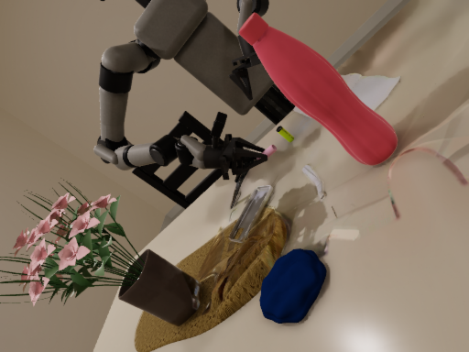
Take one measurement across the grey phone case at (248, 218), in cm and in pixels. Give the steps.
True size ~ 15.3 cm
Endpoints: (235, 241), (267, 185)
Size in the image = sqrt((267 - 235)**2 + (241 - 185)**2) = 64 px
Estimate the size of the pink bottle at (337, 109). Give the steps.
True size ~ 26.8 cm
Endpoints: (262, 34), (387, 159)
Size in the image = sqrt((387 - 262)**2 + (159 - 34)**2) = 177 px
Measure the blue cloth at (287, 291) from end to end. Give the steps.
True size ~ 12.4 cm
Endpoints: (270, 319), (314, 251)
Size in the image = sqrt((314 - 270)**2 + (319 - 251)**2) = 81 px
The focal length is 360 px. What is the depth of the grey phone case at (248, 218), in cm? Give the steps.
Depth = focal length * true size / size in the image = 360 * 15.3 / 64 = 86.1 cm
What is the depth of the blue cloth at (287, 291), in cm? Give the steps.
Depth = focal length * true size / size in the image = 360 * 12.4 / 81 = 55.1 cm
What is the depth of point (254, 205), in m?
0.839
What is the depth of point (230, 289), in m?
0.673
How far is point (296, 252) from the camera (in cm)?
56.5
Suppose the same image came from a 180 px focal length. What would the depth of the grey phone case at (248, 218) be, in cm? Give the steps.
Depth = focal length * true size / size in the image = 180 * 15.3 / 64 = 43.0 cm
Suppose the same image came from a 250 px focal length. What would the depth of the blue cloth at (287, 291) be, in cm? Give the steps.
Depth = focal length * true size / size in the image = 250 * 12.4 / 81 = 38.3 cm
